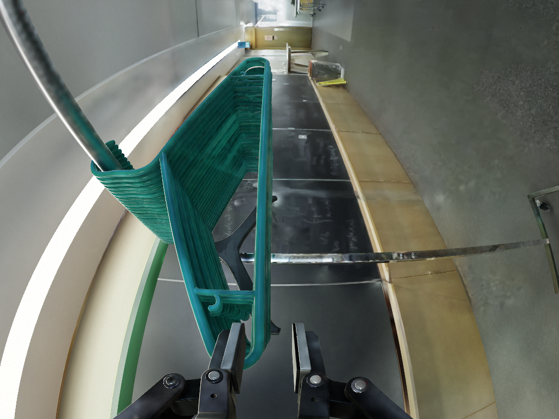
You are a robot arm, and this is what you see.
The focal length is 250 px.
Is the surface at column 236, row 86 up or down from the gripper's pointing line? You'd move up.
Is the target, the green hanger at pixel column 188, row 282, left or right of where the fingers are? The green hanger at pixel column 188, row 282? left.
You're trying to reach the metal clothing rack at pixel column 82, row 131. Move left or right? My answer: left.
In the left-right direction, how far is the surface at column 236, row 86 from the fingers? Close to 60mm to the left.
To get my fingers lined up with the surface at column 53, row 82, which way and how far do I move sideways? From here, 207mm to the left.
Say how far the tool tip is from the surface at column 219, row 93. About 309mm.
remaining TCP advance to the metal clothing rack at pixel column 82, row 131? About 101mm along the axis.
